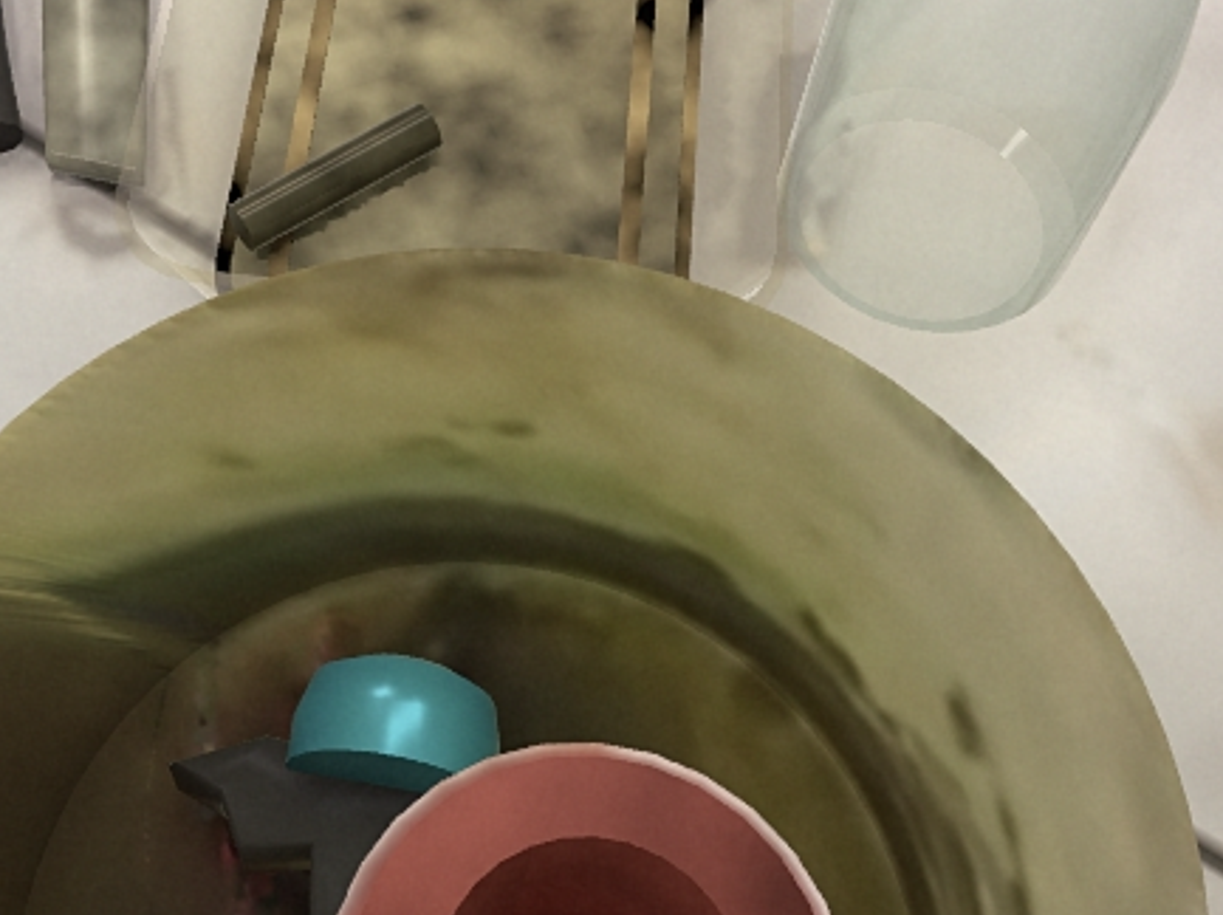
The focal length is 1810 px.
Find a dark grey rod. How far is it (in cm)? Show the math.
Pixel: (255, 210)
Endpoints: (235, 231), (434, 122)
Size in pixels = sqrt((434 - 235)^2 + (231 - 122)^2) = 227 px
Real size ≈ 4.5 cm
Depth = focal length * real size / size in pixels = 1810 * 4.5 / 227 = 35.9 cm
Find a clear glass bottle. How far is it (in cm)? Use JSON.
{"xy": [1012, 117], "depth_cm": 28.6}
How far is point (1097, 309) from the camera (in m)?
0.35
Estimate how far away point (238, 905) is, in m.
0.29
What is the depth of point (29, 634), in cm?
26.1
